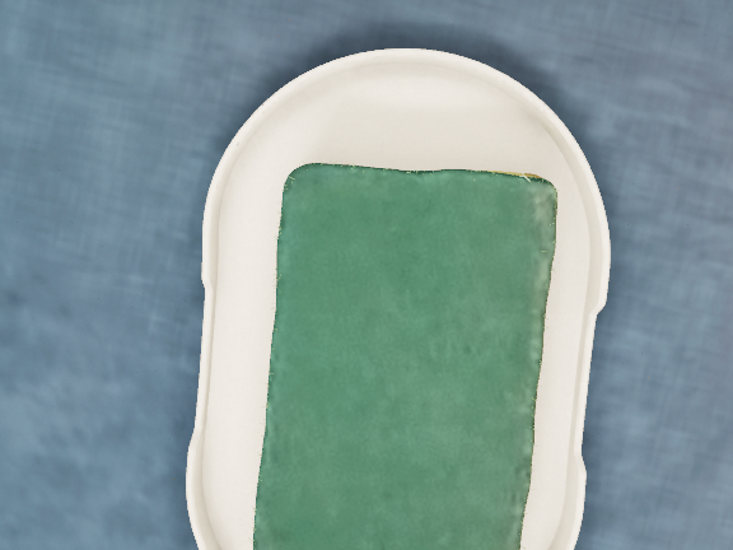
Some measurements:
What's the camera depth reading for the spot at pixel column 699, row 535? (Unit: centimetres) Format: JSON

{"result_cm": 31.3}

What is the distance between the camera and the spot at pixel column 134, row 471? (Unit: centimetres) Format: JSON

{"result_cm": 30.7}

camera to the spot at pixel column 144, row 326 distance pls
(Unit: centimetres) Format: JSON

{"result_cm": 30.2}

How far into the scene is the spot at pixel column 17, row 528, counting from the camera? (Unit: centimetres) Format: JSON

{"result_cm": 30.8}

Depth to the spot at pixel column 146, row 94, please. (Unit: centimetres) Format: JSON

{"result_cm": 29.5}

How far is the spot at pixel column 468, row 73 from me, looking through this camera? (Unit: centimetres) Format: JSON

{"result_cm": 29.1}

how about the spot at pixel column 227, row 239, is it farther than 19 cm from the camera
Format: JSON

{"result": true}

